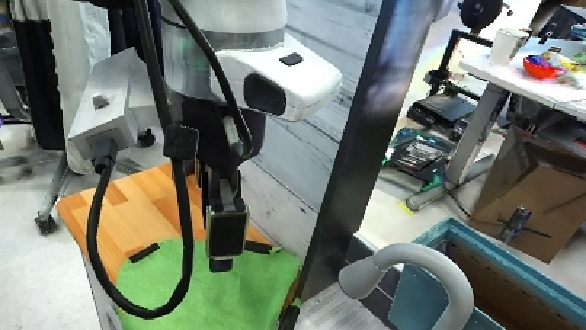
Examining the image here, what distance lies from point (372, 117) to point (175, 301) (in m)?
0.297

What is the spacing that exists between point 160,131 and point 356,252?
62.87 inches

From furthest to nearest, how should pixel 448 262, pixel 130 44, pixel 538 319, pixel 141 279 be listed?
pixel 130 44, pixel 141 279, pixel 538 319, pixel 448 262

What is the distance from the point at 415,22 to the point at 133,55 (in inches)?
9.70

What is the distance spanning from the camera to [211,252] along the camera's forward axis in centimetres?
33.2

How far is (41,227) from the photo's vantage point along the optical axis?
127.9cm

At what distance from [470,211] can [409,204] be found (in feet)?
0.850

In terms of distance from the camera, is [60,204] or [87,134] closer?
[87,134]

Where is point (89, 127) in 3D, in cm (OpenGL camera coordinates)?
(-12.4, 2.3, -24.2)

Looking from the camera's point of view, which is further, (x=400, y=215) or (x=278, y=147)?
(x=400, y=215)

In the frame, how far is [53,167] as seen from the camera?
1610 mm

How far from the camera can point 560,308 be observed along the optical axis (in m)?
0.430

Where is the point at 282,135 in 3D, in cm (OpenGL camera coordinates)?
(-1.5, 3.7, -56.1)

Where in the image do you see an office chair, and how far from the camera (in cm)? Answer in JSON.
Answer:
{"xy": [0, 70], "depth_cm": 106.8}

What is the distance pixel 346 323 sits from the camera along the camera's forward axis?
55.0 centimetres

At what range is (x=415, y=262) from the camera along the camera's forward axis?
37.6 cm

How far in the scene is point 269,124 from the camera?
0.575 meters

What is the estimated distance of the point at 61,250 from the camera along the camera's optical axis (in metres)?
1.267
